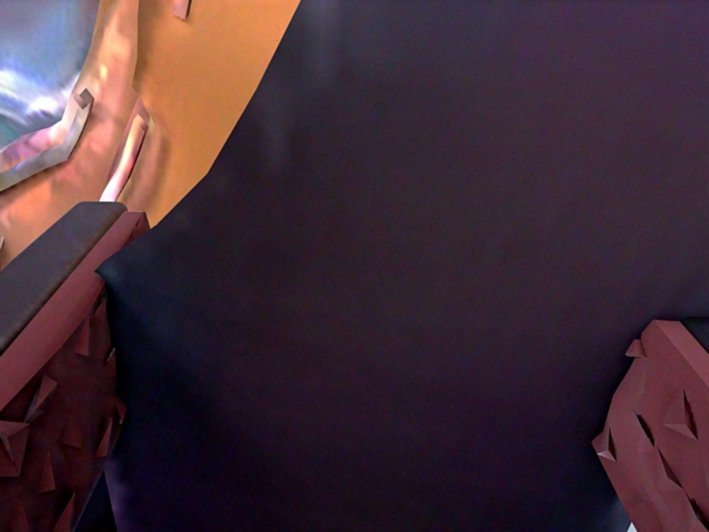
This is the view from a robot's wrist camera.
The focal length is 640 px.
> Along the viewing direction, how far away is the spot at pixel (155, 69)?
A: 27 cm
B: 15 cm
B
> Calculate the distance from the spot at pixel (415, 296) to the spot at pixel (606, 517).
A: 3 cm
B: 6 cm
C: 10 cm
A
> Compute the depth of the spot at pixel (223, 419) in camera coordinates.
A: 13 cm
B: 1 cm
C: 3 cm
D: 6 cm
D
> Checking: how far is the spot at pixel (305, 184) from my camera right now?
A: 17 cm
B: 2 cm
C: 9 cm
D: 5 cm
D
> Compare the depth of the spot at pixel (160, 193) and the spot at pixel (415, 296). Which is farther?
A: the spot at pixel (160, 193)
B: the spot at pixel (415, 296)
A
> Say the depth of the spot at pixel (606, 517).
A: 7 cm
B: 3 cm
A
> What is the depth value of the spot at pixel (128, 520)?
A: 6 cm
B: 4 cm
A
